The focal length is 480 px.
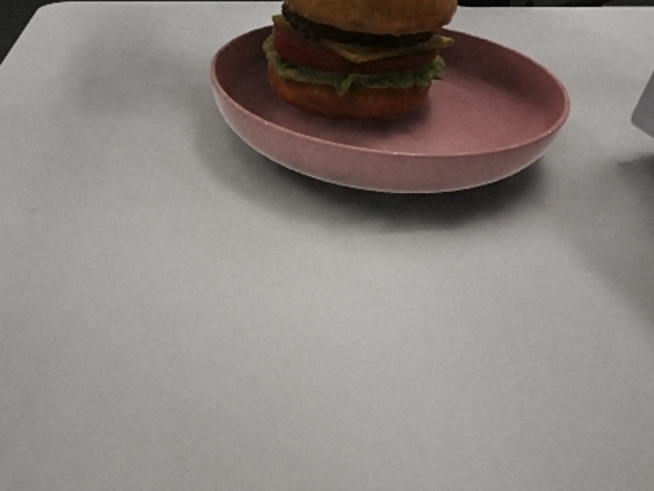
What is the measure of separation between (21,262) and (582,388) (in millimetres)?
217

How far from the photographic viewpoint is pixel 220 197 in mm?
238

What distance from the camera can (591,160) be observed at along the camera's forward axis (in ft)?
0.95

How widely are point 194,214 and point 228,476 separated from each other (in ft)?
0.41

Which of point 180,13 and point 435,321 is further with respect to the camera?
point 180,13

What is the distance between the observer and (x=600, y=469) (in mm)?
143

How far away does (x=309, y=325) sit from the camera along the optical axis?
0.587 ft

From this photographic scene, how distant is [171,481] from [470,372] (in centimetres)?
10.1

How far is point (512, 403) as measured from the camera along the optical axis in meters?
0.16

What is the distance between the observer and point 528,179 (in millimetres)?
269

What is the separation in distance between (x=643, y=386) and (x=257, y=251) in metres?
0.15

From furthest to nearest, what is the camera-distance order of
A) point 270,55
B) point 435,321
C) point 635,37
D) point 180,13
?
point 635,37 > point 180,13 > point 270,55 > point 435,321

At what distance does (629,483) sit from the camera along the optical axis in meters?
0.14

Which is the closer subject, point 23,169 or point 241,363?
point 241,363

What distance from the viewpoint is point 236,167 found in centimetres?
26.1

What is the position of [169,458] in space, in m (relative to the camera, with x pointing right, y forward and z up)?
(-0.045, 0.138, -0.061)

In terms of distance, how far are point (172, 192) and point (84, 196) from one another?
0.04 metres

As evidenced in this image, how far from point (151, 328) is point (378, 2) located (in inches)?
7.56

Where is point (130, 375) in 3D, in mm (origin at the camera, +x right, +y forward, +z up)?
(-64, 158, -43)

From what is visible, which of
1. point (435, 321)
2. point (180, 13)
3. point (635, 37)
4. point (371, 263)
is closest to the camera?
point (435, 321)

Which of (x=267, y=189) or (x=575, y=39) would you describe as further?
(x=575, y=39)

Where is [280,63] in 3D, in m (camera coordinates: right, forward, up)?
(-0.029, 0.298, 0.111)

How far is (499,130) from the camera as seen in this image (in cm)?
30.4
